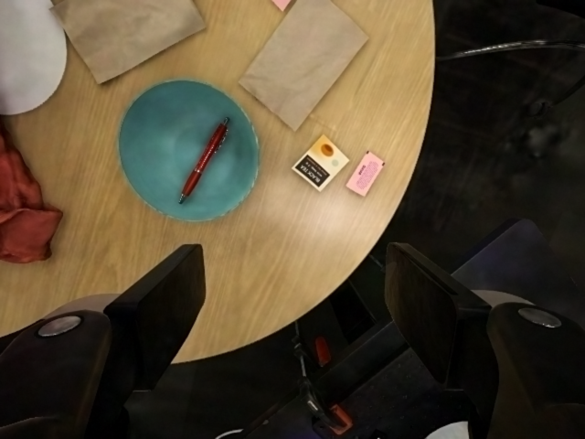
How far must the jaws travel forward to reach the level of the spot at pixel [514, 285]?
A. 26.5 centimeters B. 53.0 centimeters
A
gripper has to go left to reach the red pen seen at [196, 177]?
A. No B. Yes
B
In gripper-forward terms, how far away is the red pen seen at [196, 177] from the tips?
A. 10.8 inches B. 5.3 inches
A
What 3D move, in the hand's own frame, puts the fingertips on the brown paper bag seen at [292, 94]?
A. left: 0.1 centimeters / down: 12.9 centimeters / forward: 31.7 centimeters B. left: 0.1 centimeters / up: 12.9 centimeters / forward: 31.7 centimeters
B
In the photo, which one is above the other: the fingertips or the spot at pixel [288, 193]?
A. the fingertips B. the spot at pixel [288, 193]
B
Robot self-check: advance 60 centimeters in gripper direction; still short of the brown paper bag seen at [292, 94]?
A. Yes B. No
B
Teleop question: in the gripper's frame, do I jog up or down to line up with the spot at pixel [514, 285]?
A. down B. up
A
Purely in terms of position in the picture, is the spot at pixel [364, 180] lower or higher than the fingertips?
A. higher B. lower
A
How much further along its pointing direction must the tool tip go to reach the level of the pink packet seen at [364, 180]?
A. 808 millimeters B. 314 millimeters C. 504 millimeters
B
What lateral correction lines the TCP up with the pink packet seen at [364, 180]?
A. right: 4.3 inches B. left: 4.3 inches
A
